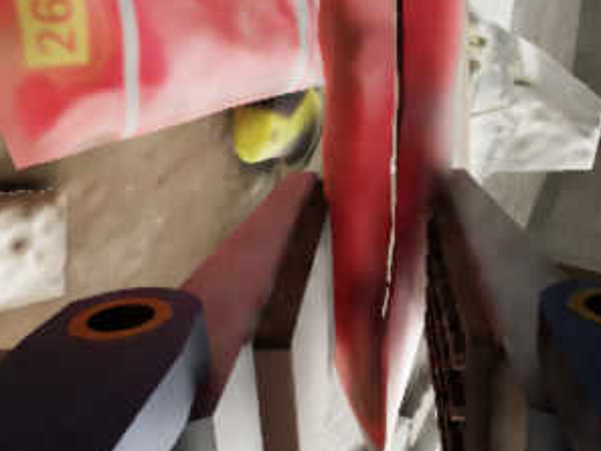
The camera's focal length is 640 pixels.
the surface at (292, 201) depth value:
0.084 meters
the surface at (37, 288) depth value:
0.177 meters
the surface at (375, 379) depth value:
0.082 meters
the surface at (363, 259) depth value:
0.079 meters
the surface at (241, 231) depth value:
0.072 meters
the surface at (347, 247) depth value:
0.081 meters
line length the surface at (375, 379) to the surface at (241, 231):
0.027 meters
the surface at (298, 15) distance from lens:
0.205 meters
